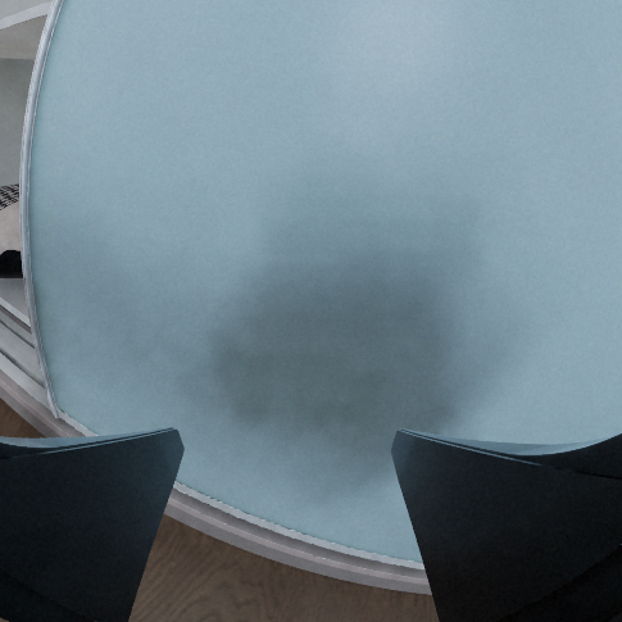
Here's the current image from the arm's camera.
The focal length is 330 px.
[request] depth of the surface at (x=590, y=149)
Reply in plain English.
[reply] That's 9.8 centimetres.
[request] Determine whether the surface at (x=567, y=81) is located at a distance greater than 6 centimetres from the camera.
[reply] Yes
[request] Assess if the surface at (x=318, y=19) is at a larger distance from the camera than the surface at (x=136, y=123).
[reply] No
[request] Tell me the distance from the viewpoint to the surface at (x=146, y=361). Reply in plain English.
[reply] Looks like 20.1 centimetres.
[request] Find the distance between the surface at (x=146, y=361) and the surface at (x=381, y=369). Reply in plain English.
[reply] Around 15.2 centimetres.
